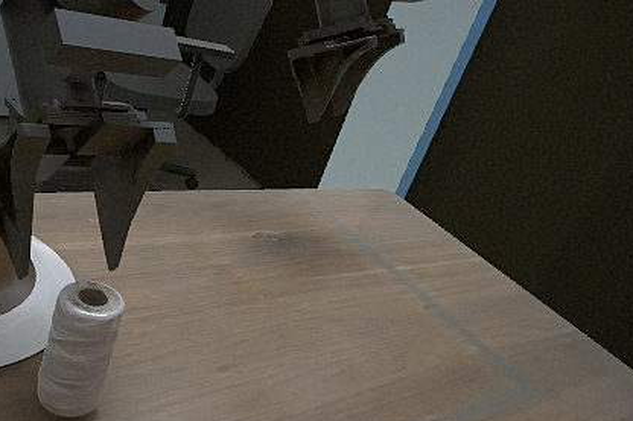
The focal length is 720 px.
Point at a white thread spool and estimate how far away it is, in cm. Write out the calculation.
Pixel: (70, 392)
Edges: (62, 416), (96, 281)
Size in pixels = √((96 - 62)² + (416 - 281)²) = 139 px
Real size ≈ 10.8 cm
Depth = focal length · real size / size in pixels = 720 · 10.8 / 139 = 55.9 cm
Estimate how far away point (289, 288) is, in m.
0.837
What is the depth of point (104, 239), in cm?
58.7
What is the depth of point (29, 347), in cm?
60.0
